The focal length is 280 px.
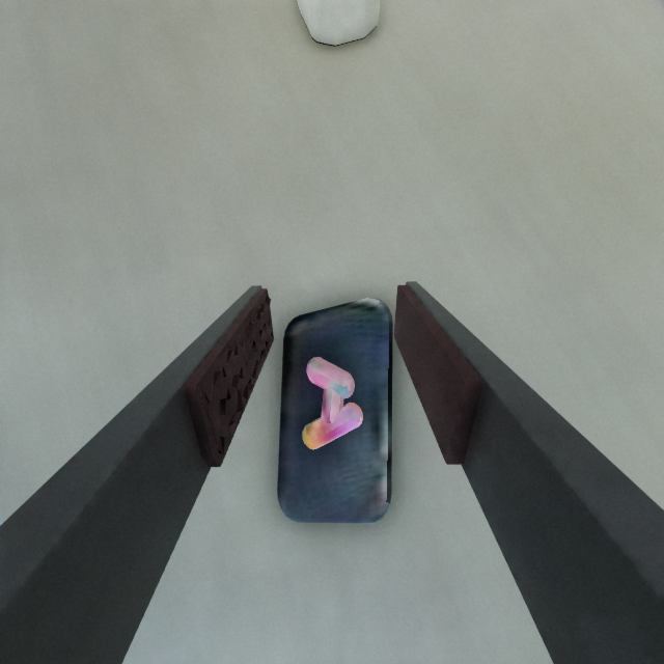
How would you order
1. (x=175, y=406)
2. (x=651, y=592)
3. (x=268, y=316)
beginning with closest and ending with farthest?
(x=651, y=592)
(x=175, y=406)
(x=268, y=316)

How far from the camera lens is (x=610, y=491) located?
27 mm

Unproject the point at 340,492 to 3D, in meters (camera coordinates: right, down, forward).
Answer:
(0.004, 0.075, 0.133)

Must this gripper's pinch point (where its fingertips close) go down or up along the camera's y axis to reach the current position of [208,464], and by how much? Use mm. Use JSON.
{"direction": "down", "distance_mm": 31}

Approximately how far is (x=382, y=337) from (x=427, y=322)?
0.08 meters

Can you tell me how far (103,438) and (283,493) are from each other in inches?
4.57

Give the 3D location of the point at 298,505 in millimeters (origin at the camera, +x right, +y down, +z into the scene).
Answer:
(-16, 81, 132)

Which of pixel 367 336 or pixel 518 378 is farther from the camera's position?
pixel 367 336

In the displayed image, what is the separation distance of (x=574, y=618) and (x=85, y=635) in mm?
48

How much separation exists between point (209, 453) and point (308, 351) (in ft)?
0.32

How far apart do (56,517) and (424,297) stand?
0.258 ft

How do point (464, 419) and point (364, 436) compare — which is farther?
point (364, 436)

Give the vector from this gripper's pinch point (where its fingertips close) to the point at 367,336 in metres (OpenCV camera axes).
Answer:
(0.018, 0.009, 0.049)

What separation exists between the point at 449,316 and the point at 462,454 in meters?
0.03

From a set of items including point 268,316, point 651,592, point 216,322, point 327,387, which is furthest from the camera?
point 327,387

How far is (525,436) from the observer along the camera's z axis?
0.115 feet

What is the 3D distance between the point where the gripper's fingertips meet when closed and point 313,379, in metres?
0.05

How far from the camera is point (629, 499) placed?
0.088 feet

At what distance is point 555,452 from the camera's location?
0.03m

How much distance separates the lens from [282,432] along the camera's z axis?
139 millimetres

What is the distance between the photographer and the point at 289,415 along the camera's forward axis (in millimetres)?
140

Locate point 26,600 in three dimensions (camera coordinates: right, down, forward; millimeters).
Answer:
(-24, 21, 23)

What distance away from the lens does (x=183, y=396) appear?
1.81 inches

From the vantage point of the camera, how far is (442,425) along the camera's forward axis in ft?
0.18

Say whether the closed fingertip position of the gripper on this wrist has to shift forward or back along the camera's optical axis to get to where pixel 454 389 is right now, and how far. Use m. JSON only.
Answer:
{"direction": "back", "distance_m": 0.050}

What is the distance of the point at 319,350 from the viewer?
0.15 meters

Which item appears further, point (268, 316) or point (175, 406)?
point (268, 316)
